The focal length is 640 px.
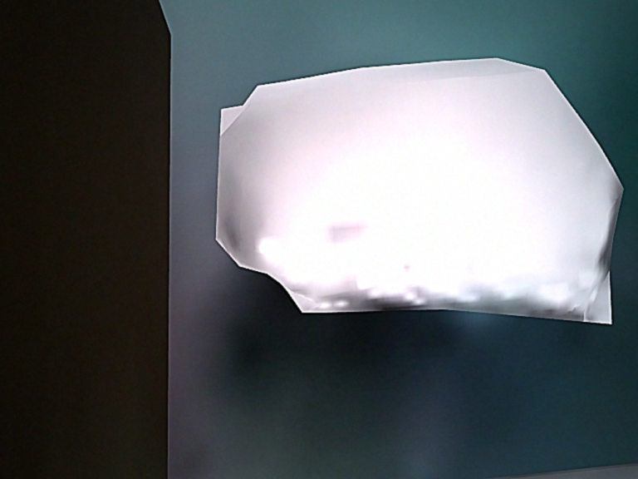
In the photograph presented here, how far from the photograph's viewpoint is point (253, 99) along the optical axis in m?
0.28

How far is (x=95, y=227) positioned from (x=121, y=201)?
0.03 m

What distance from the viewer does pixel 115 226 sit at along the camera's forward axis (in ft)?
0.71

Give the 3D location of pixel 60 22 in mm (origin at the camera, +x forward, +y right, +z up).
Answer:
(182, -74, 62)

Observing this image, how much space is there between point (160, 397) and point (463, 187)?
14.5cm

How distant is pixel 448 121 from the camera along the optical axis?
0.25 metres

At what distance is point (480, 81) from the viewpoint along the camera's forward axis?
0.26 metres

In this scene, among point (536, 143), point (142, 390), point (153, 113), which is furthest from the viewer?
point (153, 113)

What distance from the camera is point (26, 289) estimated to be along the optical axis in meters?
0.14

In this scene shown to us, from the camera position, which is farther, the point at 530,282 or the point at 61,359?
the point at 530,282

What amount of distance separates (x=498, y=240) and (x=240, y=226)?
104 millimetres

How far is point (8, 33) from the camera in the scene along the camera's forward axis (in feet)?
0.49

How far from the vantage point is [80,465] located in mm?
167

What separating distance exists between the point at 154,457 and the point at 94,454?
0.207 feet

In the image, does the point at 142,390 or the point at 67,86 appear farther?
the point at 142,390

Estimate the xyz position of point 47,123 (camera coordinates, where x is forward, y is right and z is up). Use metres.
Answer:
(0.166, -0.070, 0.030)

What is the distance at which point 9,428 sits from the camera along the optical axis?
131 millimetres
